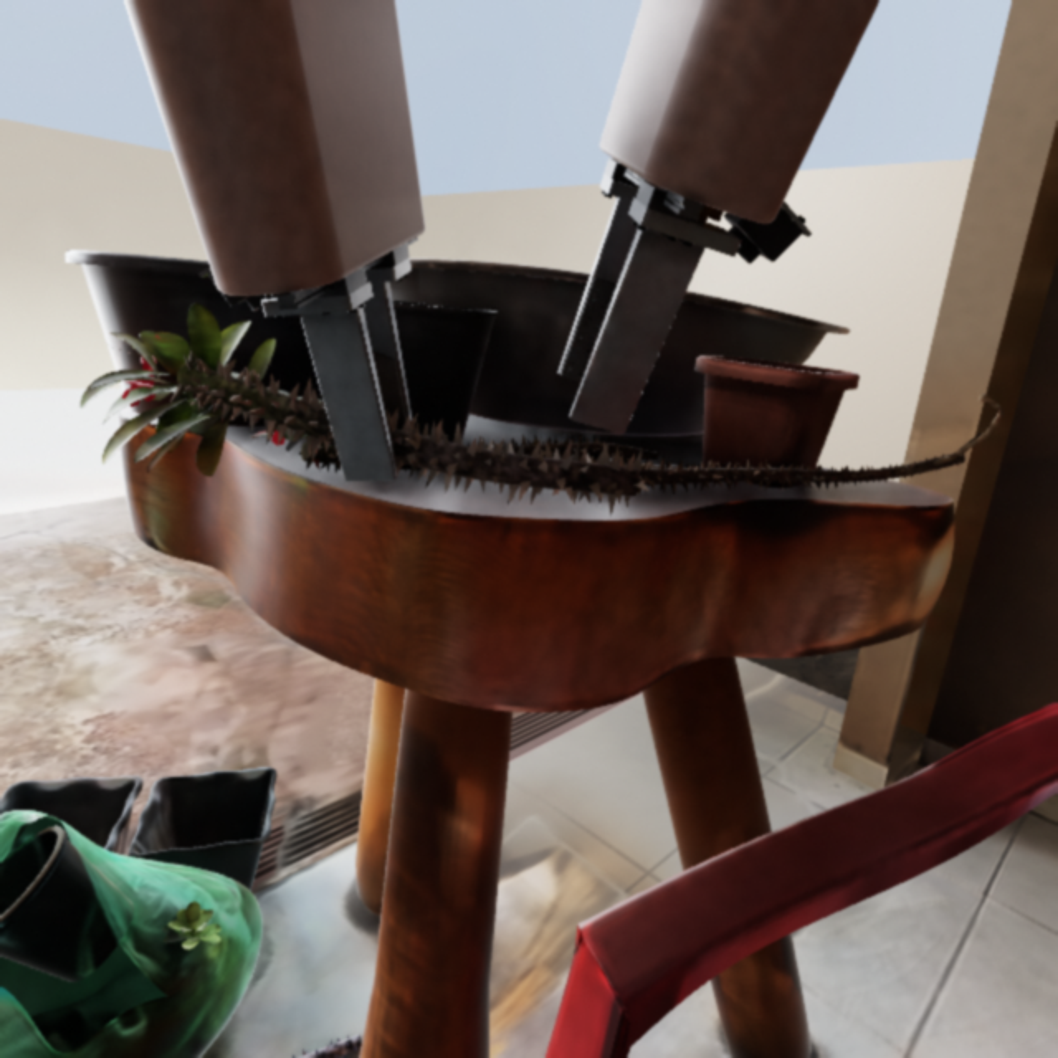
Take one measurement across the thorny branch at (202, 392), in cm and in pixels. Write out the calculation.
Real size ≈ 9.2 cm
Edge pixels: (190, 306), (214, 472)
Size in the image = √((214 − 190)² + (472 − 306)²) = 168 px
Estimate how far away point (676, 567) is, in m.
0.54
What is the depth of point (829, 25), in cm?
21.0
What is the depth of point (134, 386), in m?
0.39
